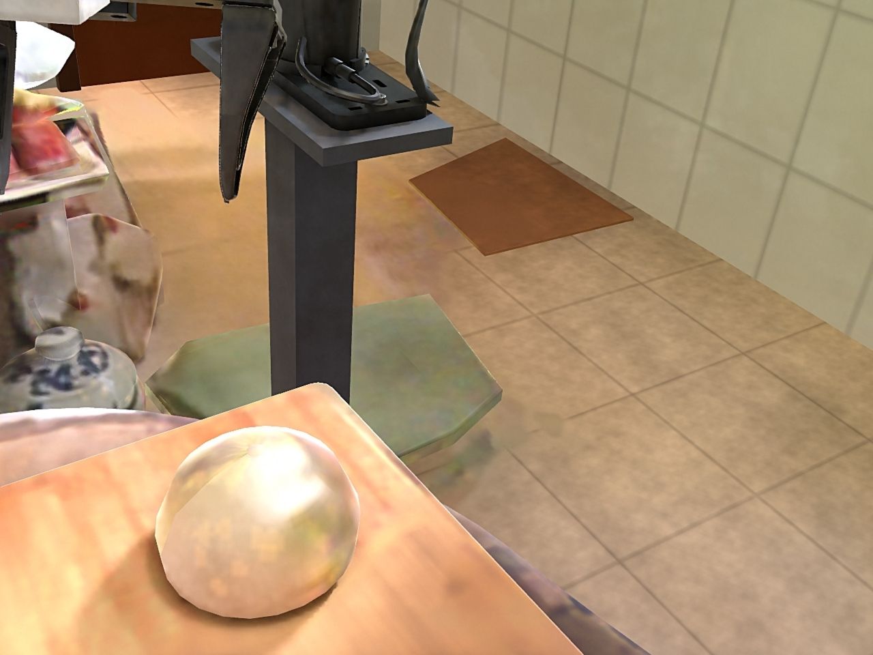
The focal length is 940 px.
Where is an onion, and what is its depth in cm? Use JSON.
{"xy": [260, 546], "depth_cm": 27.5}
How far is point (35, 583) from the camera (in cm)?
29.2
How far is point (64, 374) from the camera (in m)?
1.255
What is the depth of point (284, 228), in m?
0.711
